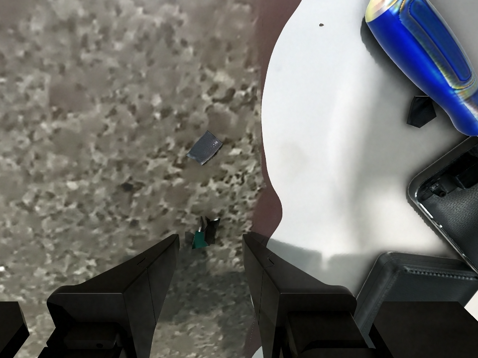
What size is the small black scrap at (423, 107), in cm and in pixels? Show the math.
True size ~ 1.8 cm
Endpoints: (419, 128), (426, 96)
Apparent size = sqrt((426 - 419)**2 + (128 - 96)**2) = 33 px
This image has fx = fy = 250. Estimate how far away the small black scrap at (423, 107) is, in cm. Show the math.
Distance from the camera = focal length * true size / apparent size = 250 * 1.8 / 33 = 13.6 cm
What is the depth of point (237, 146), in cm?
15.5
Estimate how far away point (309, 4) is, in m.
0.123
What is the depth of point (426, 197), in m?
0.167
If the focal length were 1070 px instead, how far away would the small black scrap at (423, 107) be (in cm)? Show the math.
Distance from the camera = focal length * true size / apparent size = 1070 * 1.8 / 33 = 58.4 cm
